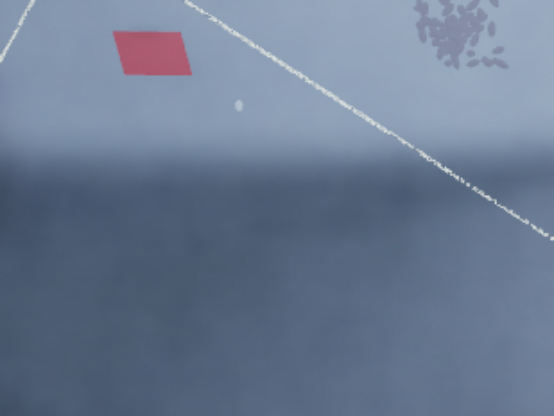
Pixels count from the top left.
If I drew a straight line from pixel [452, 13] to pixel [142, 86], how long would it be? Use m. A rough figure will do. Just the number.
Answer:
0.25
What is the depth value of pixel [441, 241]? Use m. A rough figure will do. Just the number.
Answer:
0.75
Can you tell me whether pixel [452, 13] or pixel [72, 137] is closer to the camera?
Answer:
pixel [452, 13]
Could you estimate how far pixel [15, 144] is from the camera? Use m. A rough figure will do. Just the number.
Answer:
0.77
